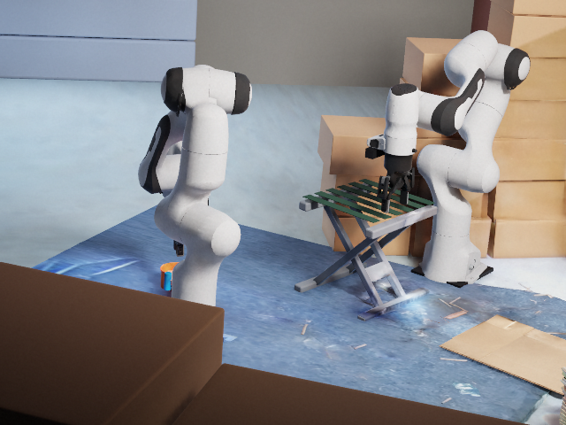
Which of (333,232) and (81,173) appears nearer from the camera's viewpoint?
(333,232)

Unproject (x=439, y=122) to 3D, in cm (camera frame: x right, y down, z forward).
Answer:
(41.2, -23.6, 332.2)

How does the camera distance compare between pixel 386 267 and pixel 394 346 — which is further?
pixel 386 267

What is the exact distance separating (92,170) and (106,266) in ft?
3.069

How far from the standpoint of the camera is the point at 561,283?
3.816 metres

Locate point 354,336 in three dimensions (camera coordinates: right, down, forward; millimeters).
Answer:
(188, 328, 3342)

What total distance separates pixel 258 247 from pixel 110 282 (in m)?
0.533

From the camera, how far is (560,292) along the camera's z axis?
147.64 inches

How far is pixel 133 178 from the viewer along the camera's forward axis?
4.495 m

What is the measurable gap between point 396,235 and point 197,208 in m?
0.761

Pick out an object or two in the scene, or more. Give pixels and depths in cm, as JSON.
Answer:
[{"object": "flat cardboard sheet", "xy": [533, 364], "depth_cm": 323.3}, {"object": "low stool", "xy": [344, 194], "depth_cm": 356.7}]

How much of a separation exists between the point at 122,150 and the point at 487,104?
1.651 m

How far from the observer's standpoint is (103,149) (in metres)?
4.800

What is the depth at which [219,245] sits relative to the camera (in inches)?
117.17

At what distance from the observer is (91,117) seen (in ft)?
17.066

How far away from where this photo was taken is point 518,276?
3.848 metres

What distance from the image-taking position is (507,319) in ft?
11.439

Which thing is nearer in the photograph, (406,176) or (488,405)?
(488,405)
